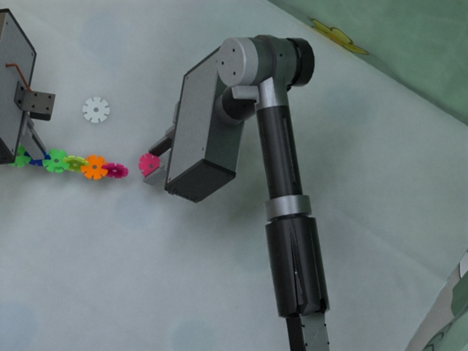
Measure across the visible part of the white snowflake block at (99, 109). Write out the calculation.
Physical size ≈ 3.2 cm
Opposite edges: (82, 109), (109, 109)
Apparent size = 109 - 82 = 27 px
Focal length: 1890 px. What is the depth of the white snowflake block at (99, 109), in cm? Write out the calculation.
Depth = focal length * physical size / apparent size = 1890 * 3.2 / 27 = 224.0 cm
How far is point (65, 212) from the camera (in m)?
2.23
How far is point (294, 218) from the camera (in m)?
1.90
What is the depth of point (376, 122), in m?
2.28
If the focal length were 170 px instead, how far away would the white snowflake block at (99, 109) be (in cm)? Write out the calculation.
Depth = focal length * physical size / apparent size = 170 * 3.2 / 27 = 20.1 cm
